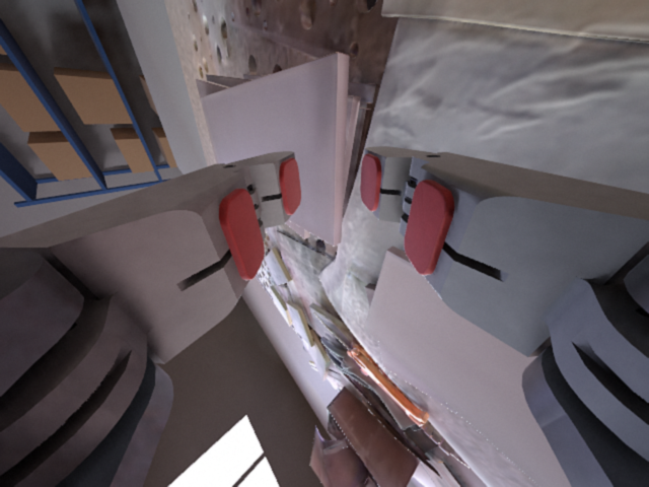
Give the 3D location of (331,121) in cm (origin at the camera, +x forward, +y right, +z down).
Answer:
(11.8, 0.4, -7.6)

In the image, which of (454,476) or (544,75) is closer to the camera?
(544,75)

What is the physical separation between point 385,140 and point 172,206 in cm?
15.0

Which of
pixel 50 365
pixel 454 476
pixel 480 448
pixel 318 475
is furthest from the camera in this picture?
pixel 318 475

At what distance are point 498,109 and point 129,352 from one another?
0.550 ft

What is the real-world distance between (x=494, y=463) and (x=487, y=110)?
1.008 feet

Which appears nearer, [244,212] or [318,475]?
[244,212]

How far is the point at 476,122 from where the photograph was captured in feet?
0.348

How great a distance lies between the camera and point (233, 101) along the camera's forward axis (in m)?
0.199

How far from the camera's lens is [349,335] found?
0.357 m

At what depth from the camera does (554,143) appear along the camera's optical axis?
0.293ft

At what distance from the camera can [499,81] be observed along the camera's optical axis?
94mm

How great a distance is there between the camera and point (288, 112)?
143 mm

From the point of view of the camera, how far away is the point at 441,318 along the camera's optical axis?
0.477 ft

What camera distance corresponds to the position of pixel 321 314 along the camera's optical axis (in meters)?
0.402

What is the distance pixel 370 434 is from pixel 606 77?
57.1 cm

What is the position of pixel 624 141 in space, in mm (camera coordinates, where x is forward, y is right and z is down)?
(77, 121, -41)
